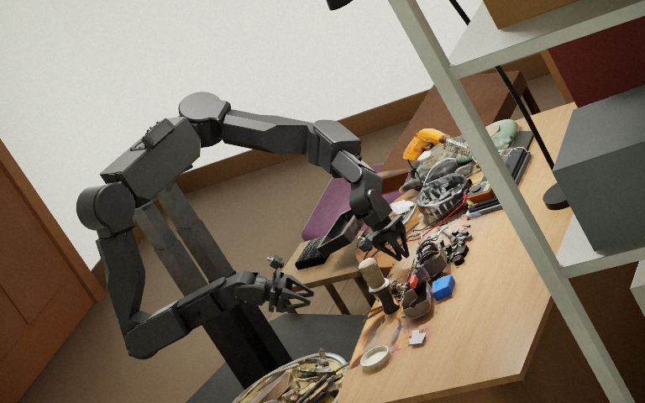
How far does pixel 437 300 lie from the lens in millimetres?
3769

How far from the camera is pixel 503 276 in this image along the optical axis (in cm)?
370.4

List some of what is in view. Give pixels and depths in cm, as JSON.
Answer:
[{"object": "dark open box", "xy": [348, 225], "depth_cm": 466.7}, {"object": "orange multimeter", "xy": [478, 191], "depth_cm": 404.6}, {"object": "orange soldering gun", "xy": [434, 137], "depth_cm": 427.2}]

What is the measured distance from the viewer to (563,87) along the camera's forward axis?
5.618m

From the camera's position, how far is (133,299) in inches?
160.37

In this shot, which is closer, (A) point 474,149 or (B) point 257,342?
(A) point 474,149

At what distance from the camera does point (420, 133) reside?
14.070 feet

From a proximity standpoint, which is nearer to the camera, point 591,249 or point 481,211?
point 591,249

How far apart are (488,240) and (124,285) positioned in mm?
958

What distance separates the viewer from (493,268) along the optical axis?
12.358ft

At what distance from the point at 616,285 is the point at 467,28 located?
1443 millimetres

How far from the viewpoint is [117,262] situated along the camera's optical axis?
13.323ft

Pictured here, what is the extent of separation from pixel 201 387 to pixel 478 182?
113.0 centimetres

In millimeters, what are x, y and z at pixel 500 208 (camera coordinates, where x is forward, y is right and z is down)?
(4014, 462, 18)

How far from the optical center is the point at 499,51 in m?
2.504

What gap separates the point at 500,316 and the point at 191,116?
1131 millimetres

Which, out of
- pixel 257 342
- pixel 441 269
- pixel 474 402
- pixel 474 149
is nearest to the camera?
pixel 474 149

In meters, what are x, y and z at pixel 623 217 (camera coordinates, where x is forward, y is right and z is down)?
(2.629, 0.510, 0.028)
